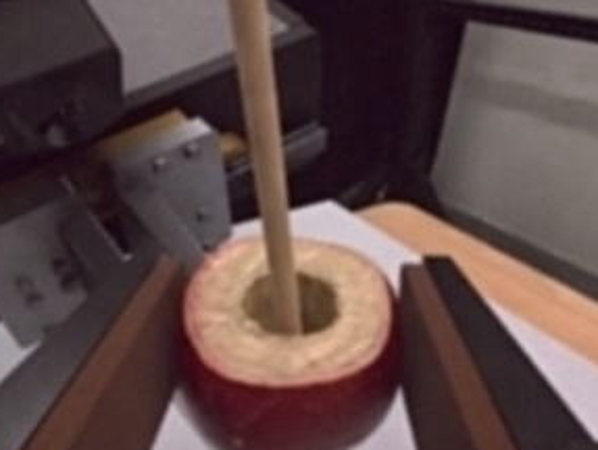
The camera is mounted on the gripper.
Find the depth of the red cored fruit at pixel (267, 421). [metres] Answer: About 0.065 metres
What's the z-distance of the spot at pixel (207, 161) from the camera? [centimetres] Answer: About 14.3 centimetres
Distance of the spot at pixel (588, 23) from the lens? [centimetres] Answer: About 108.4 centimetres
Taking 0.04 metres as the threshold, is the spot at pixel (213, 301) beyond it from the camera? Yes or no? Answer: Yes
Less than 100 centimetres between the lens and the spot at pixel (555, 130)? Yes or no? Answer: No
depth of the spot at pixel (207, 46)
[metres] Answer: About 0.156 metres
